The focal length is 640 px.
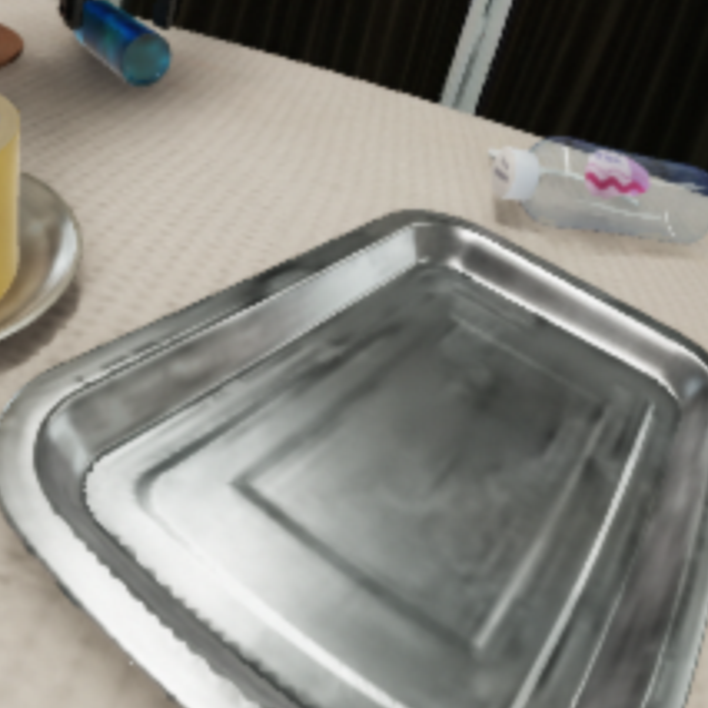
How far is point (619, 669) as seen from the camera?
0.492 feet

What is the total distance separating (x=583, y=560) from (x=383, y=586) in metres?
0.065

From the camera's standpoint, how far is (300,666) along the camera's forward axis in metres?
0.144

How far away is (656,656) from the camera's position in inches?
5.71

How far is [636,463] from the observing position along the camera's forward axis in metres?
0.229

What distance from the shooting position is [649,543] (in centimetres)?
19.5

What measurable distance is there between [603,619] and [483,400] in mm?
96

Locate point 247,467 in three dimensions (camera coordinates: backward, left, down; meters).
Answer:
(-0.187, 0.031, 0.034)

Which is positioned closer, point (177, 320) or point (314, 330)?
point (177, 320)

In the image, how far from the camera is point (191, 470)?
180mm

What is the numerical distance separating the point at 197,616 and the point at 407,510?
0.071 m

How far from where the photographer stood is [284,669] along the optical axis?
142mm

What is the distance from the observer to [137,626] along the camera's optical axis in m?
0.124

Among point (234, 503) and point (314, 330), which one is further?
point (314, 330)

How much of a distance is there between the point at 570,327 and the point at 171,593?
0.711 feet

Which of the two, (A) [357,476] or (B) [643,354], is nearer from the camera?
(A) [357,476]

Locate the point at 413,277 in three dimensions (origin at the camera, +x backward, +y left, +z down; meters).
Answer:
(-0.296, -0.028, -0.035)

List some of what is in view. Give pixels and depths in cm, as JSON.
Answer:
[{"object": "blue bottle", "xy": [114, 44], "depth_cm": 37.3}, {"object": "round steel plate", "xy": [54, 227], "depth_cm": 23.8}, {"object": "steel tray", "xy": [476, 523], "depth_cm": 19.2}, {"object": "clear plastic bottle", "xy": [679, 214], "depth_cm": 38.3}]
